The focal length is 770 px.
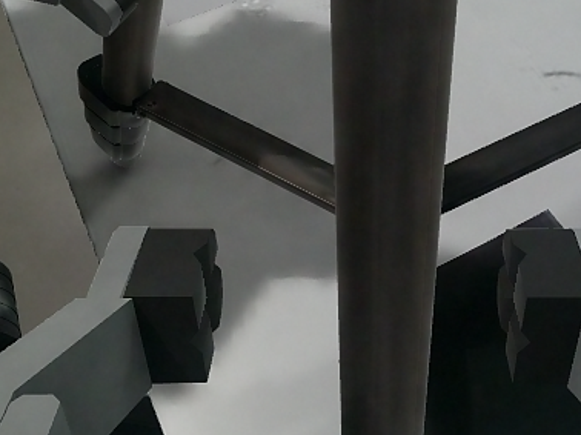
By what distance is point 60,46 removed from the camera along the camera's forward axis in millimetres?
448

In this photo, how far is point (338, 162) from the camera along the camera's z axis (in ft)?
0.416

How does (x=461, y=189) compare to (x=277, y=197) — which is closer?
(x=461, y=189)

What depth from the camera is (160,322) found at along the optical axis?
11.0 centimetres

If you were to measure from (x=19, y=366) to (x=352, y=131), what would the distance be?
0.057 meters

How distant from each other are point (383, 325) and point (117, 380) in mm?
54

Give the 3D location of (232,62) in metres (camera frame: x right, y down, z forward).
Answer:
(-0.032, -0.087, 0.432)

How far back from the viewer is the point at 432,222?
5.17 inches

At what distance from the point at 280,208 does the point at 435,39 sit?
10.95 inches

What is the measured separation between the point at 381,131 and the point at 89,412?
57 mm

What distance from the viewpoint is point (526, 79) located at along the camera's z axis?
1.347ft

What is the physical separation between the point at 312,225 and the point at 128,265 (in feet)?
0.879

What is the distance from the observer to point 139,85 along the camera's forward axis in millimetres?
313

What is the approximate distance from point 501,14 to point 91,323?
1.270 feet

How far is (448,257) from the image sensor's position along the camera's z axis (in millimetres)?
363

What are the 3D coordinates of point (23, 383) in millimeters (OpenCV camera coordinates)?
(-31, 19, 95)

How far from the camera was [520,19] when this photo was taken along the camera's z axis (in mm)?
432

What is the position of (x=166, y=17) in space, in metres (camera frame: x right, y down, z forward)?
(-0.072, -0.117, 0.453)

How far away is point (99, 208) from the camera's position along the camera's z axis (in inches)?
15.46
